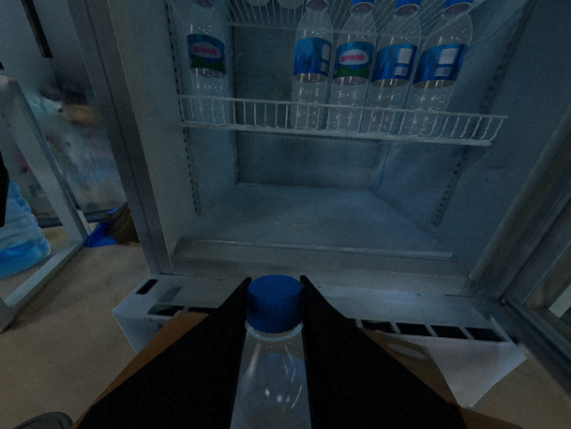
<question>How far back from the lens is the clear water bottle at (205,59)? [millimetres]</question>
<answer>261 millimeters</answer>
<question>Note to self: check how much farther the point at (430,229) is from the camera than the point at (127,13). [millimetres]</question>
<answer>200 millimeters</answer>
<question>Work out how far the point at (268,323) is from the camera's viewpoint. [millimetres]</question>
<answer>84 millimeters</answer>
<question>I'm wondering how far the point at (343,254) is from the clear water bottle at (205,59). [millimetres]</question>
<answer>383 millimeters</answer>
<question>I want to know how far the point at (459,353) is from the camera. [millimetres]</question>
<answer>271 millimeters</answer>
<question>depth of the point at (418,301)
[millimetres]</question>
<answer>309 millimeters</answer>
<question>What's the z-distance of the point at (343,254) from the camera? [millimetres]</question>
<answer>335 millimeters</answer>
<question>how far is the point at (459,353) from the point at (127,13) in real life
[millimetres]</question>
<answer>624 millimeters</answer>
